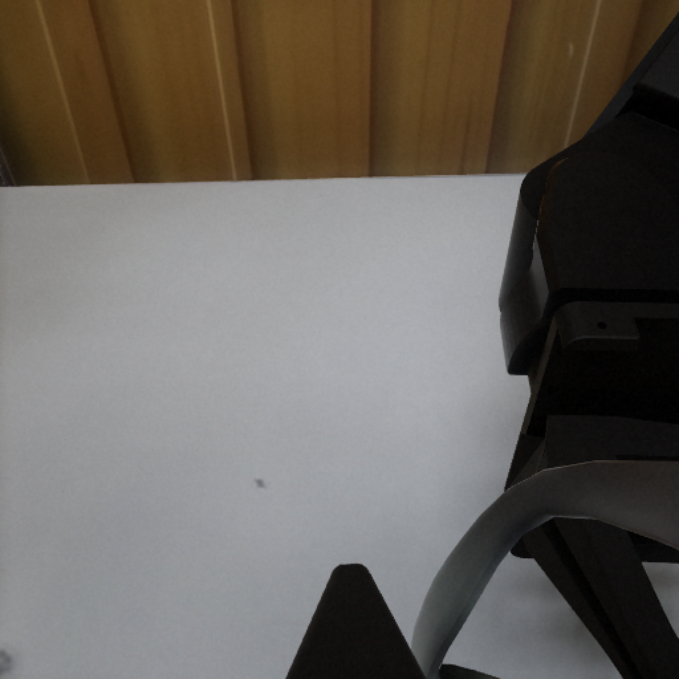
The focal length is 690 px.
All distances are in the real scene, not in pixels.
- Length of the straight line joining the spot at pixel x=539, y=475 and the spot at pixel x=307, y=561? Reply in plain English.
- About 29 centimeters.
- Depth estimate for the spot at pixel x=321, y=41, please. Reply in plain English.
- Around 61 centimeters.
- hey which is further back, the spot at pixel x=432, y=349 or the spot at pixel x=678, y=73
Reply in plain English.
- The spot at pixel x=432, y=349, I'd say.
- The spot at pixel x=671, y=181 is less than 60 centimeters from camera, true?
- Yes.
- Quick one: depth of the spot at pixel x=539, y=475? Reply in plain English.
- The depth is 8 centimeters.
